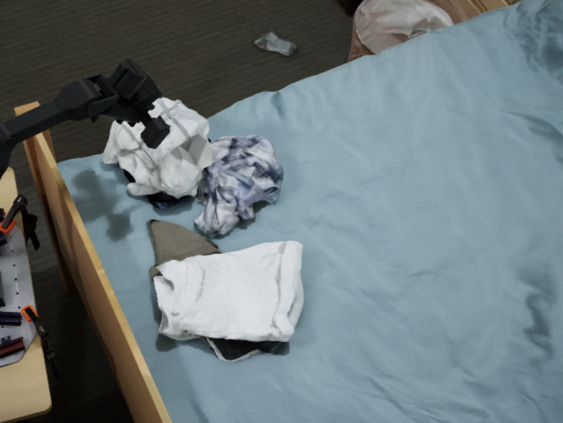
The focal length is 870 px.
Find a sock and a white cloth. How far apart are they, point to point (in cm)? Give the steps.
Sock: pixel (282, 44), depth ≈ 363.6 cm
White cloth: pixel (210, 305), depth ≈ 204.9 cm
Gap across the image ≈ 93.1 cm
Depth gap = 363.6 - 204.9 = 158.7 cm
Straight-line distance = sqrt(gap across the image^2 + depth gap^2) = sqrt(93.1^2 + 158.7^2) = 184.0 cm
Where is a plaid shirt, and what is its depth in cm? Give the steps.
Position in the image: (235, 160)
Opposite edges: (235, 225), (246, 136)
Apparent size = sqrt((246 - 235)^2 + (225 - 136)^2) = 90 px
Physical size ≈ 23.5 cm
Depth = focal length * physical size / apparent size = 870 * 23.5 / 90 = 227.2 cm
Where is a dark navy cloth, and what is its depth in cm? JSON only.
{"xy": [157, 202], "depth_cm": 223.8}
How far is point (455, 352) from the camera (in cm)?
210.6
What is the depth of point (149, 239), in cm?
219.5
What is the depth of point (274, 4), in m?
3.78
